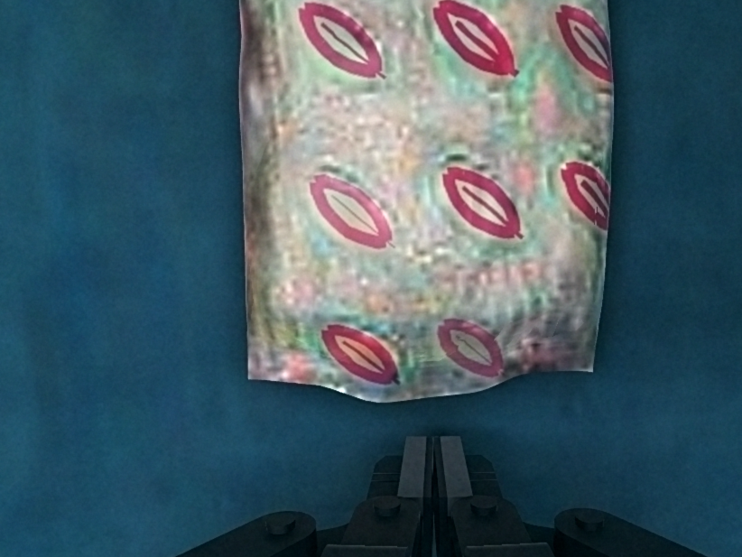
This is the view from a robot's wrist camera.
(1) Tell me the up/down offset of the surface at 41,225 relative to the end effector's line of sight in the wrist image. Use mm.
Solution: 62 mm up
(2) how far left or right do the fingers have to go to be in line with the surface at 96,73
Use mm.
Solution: 89 mm left
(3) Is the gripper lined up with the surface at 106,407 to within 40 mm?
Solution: no
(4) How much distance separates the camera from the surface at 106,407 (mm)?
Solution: 167 mm
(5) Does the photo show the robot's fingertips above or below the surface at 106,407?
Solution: below
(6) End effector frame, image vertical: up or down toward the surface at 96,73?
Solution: up
